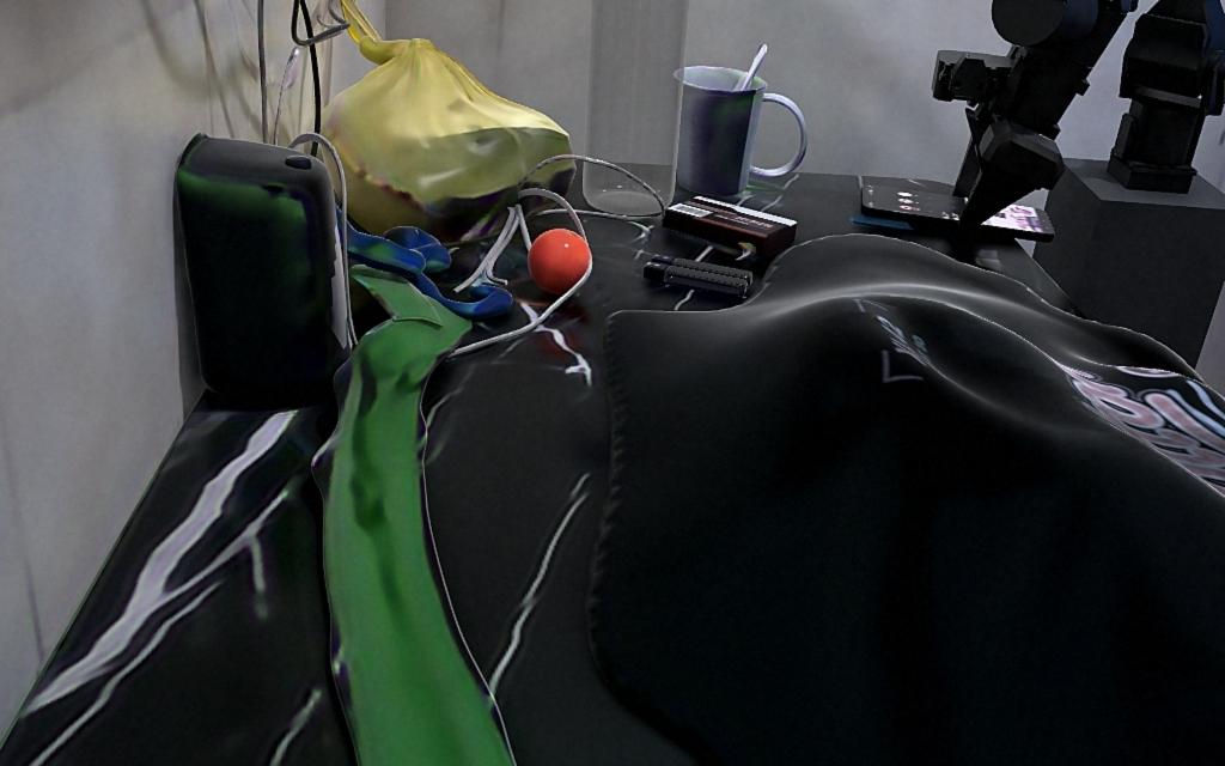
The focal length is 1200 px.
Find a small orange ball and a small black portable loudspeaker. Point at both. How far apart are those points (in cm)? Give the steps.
Small orange ball: at (561, 271), depth ~ 81.3 cm
Small black portable loudspeaker: at (275, 305), depth ~ 64.2 cm
Difference in the image plane ~ 15.0 cm
Depth difference = 81.3 - 64.2 = 17.1 cm
Distance = sqrt(difference in the image plane**2 + depth difference**2) = sqrt(15.0**2 + 17.1**2) = 22.7 cm
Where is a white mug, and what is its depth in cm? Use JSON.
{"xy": [702, 129], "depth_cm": 102.5}
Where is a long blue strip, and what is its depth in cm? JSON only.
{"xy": [422, 251], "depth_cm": 82.6}
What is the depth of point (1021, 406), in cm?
59.4
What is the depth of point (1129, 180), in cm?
117.1
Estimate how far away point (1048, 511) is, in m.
0.508
